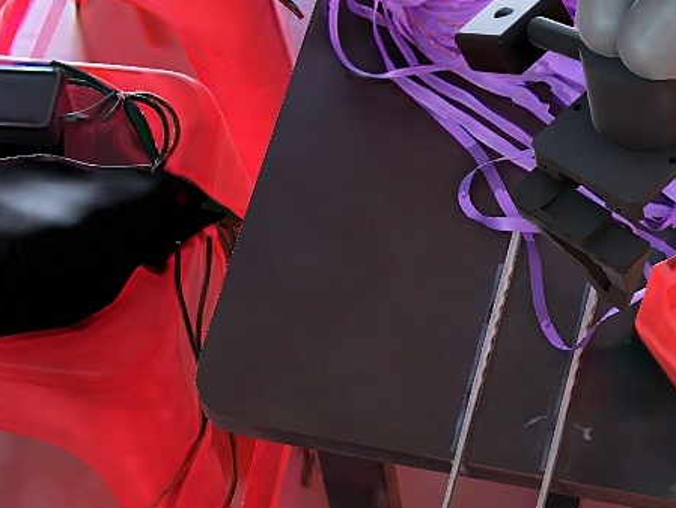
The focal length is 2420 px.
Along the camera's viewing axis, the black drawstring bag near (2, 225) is 166 centimeters out.
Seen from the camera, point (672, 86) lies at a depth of 107 centimeters.
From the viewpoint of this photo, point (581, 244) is 111 centimeters away.
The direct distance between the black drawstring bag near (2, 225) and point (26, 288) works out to 5 centimeters.
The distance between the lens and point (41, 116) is 173 centimeters.
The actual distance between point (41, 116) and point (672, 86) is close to 75 centimeters.
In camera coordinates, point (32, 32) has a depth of 227 centimeters.
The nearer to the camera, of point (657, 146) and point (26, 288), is point (657, 146).
